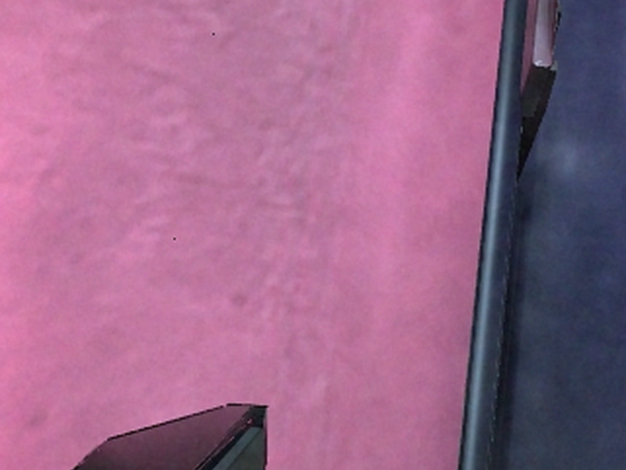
42 cm — is point (353, 430) closer than that to the camera?
Yes
From where this photo was taken, how far away is point (400, 453) (cm)? Leave out the unit.
19.2
Compute the depth of point (391, 147) in camera coordinates. Give it in cm. Leave out the unit.
20.8
How far does point (293, 156) lie from the point of view of this shot (cm)? Leave out the unit.
20.9
What depth does the camera see point (586, 449) at (cm)? Leave out the unit.
18.6
